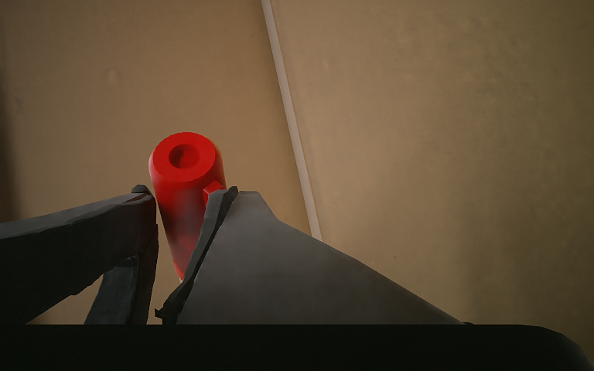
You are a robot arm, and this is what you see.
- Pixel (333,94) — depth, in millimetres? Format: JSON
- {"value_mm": 248}
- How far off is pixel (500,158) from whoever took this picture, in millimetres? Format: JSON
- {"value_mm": 225}
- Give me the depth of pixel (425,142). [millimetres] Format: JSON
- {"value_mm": 234}
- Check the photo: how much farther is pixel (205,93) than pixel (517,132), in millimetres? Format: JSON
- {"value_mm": 77}
